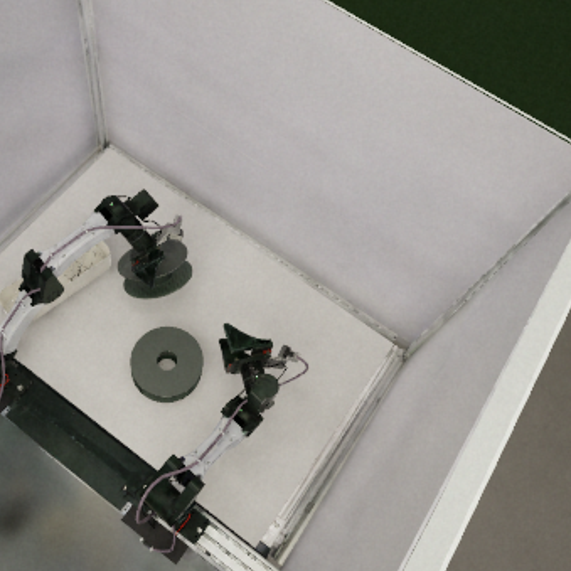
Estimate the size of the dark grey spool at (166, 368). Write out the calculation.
True span ≈ 20.9 cm
Edges: (166, 326), (166, 402)
Apparent span = 402 − 326 = 76 px
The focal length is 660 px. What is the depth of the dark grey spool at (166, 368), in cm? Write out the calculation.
Depth = focal length × true span / apparent span = 660 × 20.9 / 76 = 181.5 cm
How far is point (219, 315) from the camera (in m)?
1.961
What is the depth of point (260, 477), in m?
1.760
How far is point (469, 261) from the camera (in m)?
1.574
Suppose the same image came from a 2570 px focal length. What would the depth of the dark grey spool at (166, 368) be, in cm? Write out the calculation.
Depth = focal length × true span / apparent span = 2570 × 20.9 / 76 = 706.7 cm
